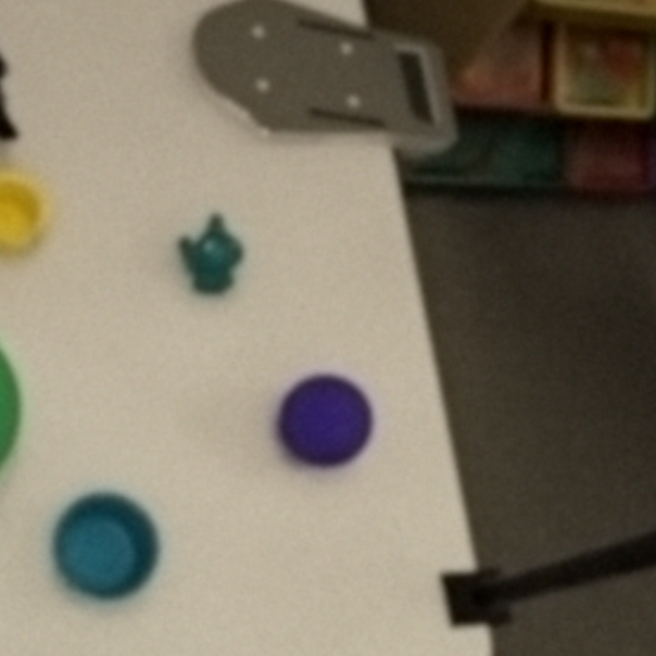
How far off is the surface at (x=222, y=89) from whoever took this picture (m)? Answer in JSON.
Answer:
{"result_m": 0.907}
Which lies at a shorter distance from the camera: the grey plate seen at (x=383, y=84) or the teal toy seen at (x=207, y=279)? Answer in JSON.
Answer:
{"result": "teal toy"}
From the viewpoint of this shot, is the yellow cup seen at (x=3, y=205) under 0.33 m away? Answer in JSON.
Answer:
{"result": false}
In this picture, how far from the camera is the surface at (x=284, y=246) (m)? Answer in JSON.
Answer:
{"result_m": 0.883}
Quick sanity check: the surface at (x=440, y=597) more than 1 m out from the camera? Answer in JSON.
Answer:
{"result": false}
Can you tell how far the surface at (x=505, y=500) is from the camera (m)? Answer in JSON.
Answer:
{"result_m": 1.667}
